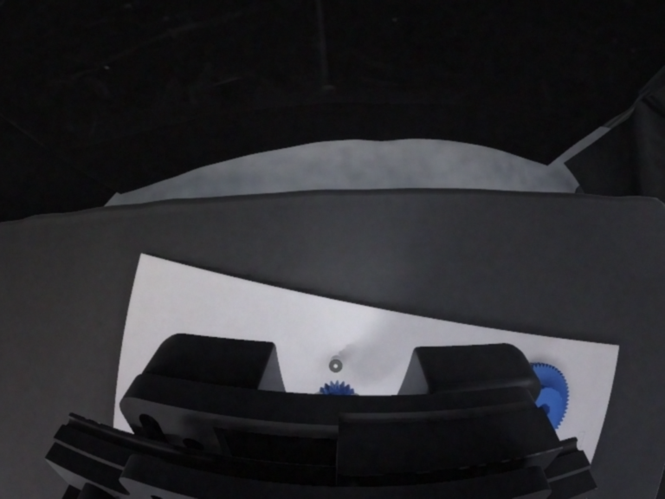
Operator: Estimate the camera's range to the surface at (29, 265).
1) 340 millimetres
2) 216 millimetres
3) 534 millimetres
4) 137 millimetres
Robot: 2
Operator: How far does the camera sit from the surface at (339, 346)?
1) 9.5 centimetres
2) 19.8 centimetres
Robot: 2
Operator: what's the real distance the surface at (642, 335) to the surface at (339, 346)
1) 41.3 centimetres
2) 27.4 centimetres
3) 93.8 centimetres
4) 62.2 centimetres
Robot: 2
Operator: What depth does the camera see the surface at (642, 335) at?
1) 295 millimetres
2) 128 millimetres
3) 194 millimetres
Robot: 3
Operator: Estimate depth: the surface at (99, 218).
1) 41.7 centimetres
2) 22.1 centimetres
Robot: 2
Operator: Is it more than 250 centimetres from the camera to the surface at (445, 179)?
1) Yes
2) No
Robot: 2
